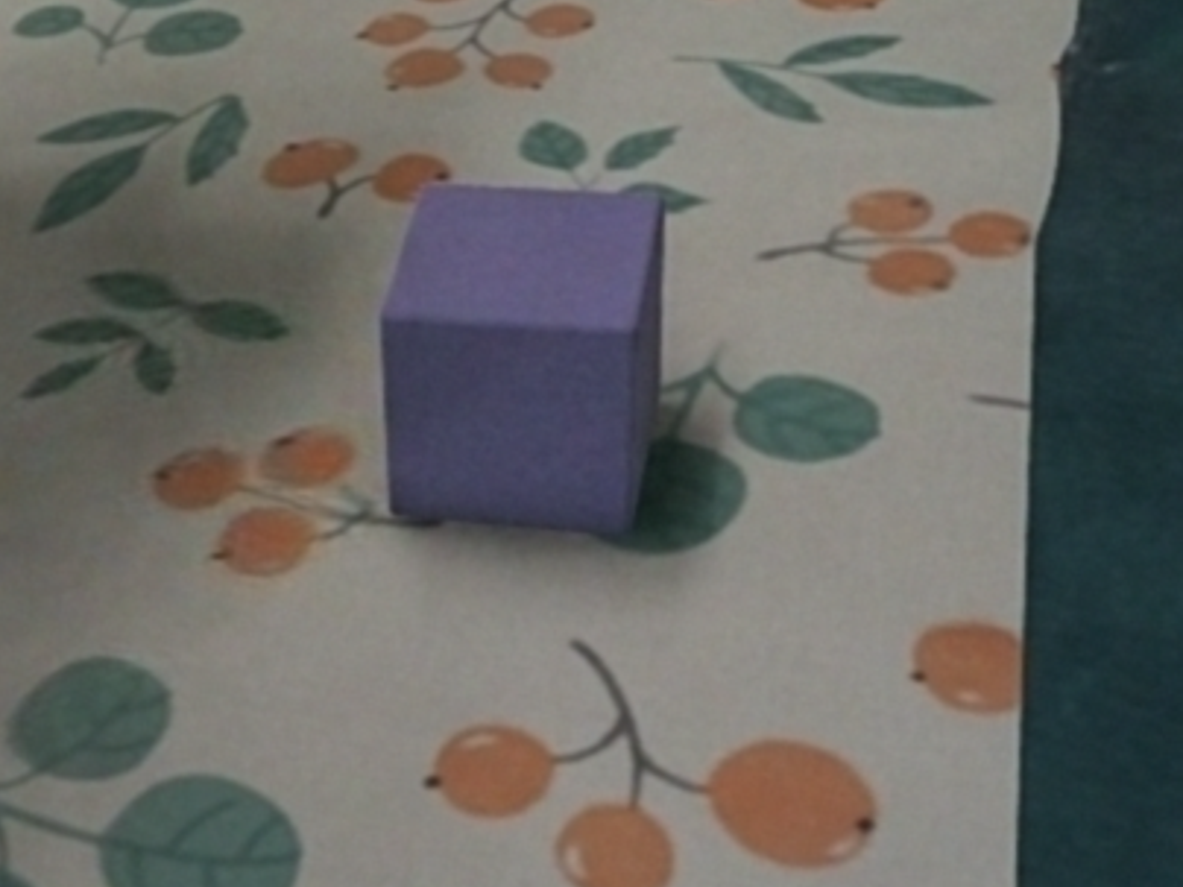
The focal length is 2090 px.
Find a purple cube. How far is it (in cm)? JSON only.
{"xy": [549, 346], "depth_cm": 40.4}
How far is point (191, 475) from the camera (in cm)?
45.5
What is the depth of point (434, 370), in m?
0.413
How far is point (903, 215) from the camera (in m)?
0.522
